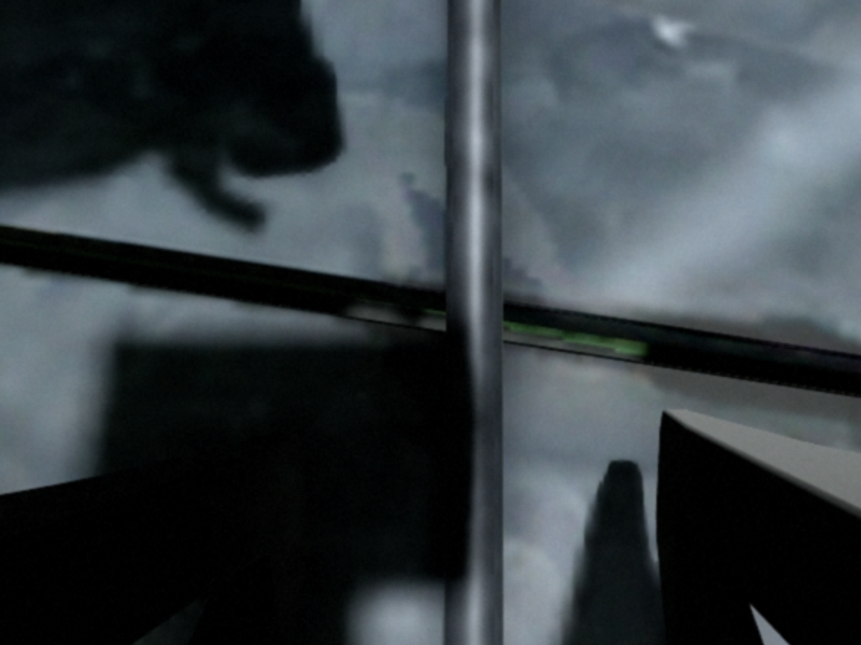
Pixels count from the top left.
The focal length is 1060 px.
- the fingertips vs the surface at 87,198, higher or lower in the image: Lower.
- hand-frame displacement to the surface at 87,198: Left: 5.2 cm, up: 2.1 cm, forward: 3.5 cm.
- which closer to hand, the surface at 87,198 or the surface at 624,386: The surface at 624,386.
